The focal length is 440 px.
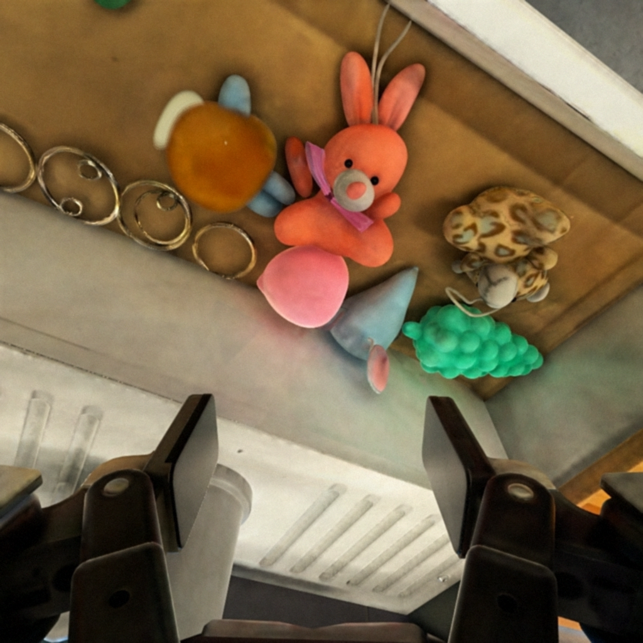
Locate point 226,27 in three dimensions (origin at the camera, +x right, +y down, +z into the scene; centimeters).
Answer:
(-3.7, -11.3, 17.0)

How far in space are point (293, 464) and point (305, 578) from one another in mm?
104

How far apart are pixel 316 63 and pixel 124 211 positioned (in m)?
0.119

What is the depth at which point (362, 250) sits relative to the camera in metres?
0.189

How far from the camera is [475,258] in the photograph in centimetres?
21.2

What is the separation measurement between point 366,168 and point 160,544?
0.149m

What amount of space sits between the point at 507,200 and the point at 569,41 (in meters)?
0.085

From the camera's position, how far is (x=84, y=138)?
20.0cm

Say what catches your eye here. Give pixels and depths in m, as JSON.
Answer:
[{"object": "salmon pink plush toy", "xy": [369, 174], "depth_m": 0.177}, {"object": "leopard print plush toy", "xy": [502, 247], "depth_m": 0.201}, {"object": "green bumpy toy", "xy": [473, 351], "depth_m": 0.241}, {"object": "light blue plush toy", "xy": [362, 332], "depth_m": 0.241}, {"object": "metal rings", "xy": [186, 234], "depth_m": 0.231}, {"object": "orange toy", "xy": [201, 155], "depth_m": 0.177}]

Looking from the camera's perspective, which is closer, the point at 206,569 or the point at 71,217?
the point at 206,569

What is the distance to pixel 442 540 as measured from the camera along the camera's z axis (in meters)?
0.236

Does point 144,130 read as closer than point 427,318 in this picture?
Yes

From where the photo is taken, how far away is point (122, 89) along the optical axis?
7.35 inches

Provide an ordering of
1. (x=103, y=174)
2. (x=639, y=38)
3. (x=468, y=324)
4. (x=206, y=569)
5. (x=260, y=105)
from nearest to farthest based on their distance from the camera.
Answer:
1. (x=206, y=569)
2. (x=260, y=105)
3. (x=103, y=174)
4. (x=468, y=324)
5. (x=639, y=38)

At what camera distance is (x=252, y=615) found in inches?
9.30

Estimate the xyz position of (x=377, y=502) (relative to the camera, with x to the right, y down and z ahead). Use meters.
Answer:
(0.026, 0.086, 0.210)

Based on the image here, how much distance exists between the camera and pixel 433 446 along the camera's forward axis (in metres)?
0.116

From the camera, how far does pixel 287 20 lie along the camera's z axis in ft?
0.548
